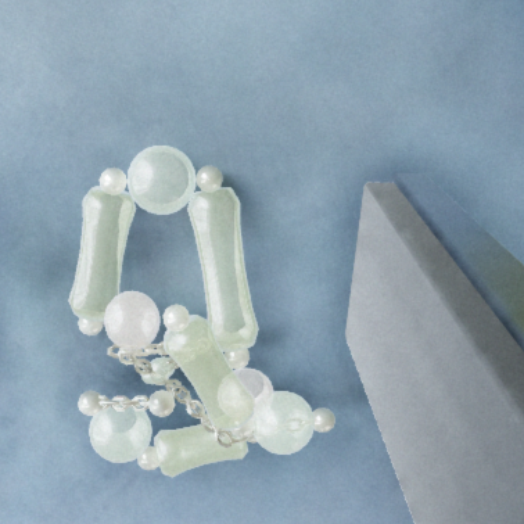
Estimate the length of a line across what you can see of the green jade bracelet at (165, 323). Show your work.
Actual size ≈ 3.8 cm
Edge pixels: (101, 177), (226, 460)
Apparent size = √((226 − 101)² + (460 − 177)²) = 309 px
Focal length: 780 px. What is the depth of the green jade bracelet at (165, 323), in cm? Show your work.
Distance = focal length × actual size / apparent size = 780 × 3.8 / 309 = 9.6 cm
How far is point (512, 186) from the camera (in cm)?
9.3
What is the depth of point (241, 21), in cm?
8.9
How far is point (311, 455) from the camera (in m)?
0.10
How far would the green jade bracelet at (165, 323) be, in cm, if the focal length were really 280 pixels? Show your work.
Distance = focal length × actual size / apparent size = 280 × 3.8 / 309 = 3.4 cm
